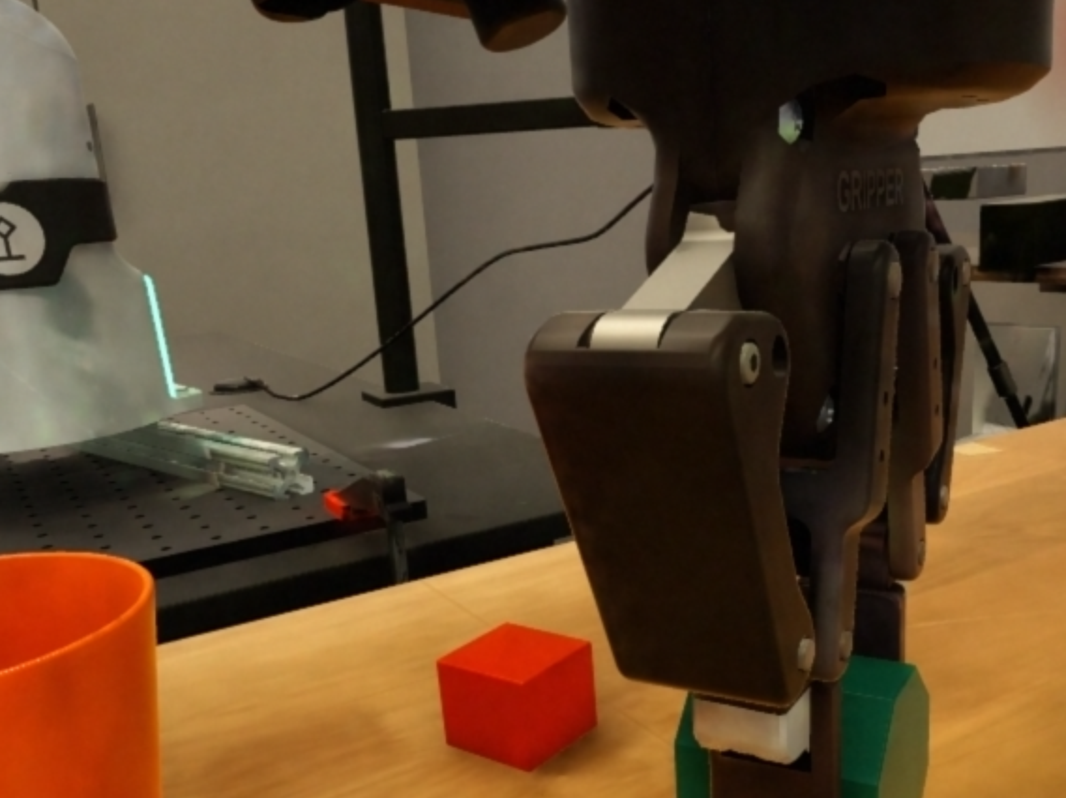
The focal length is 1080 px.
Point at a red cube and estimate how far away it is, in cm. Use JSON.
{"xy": [516, 688], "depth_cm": 29.5}
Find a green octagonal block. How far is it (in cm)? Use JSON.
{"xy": [877, 729], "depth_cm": 18.4}
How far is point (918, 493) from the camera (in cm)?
20.6
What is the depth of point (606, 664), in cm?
36.8
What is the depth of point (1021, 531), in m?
0.48
